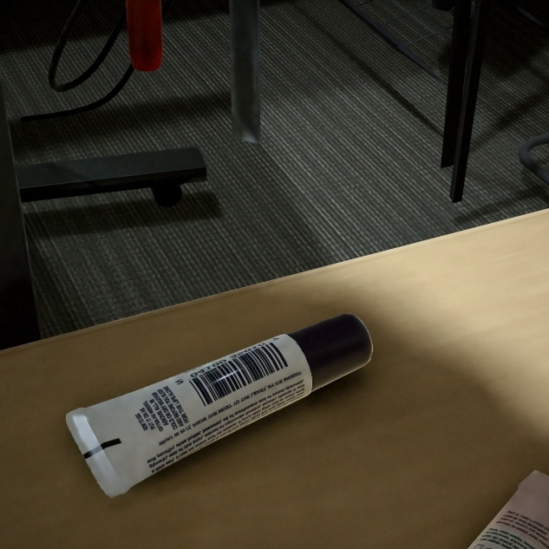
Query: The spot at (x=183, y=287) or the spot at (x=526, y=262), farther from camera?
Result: the spot at (x=183, y=287)
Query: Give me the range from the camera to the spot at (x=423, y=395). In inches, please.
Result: 13.0 inches
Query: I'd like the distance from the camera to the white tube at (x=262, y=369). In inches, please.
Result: 12.4 inches
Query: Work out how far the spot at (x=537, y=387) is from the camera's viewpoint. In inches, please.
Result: 13.1 inches
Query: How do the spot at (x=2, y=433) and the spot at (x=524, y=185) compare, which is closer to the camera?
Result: the spot at (x=2, y=433)
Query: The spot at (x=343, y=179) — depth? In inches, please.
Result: 74.8 inches
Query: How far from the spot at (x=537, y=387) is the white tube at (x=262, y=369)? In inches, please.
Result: 3.1 inches
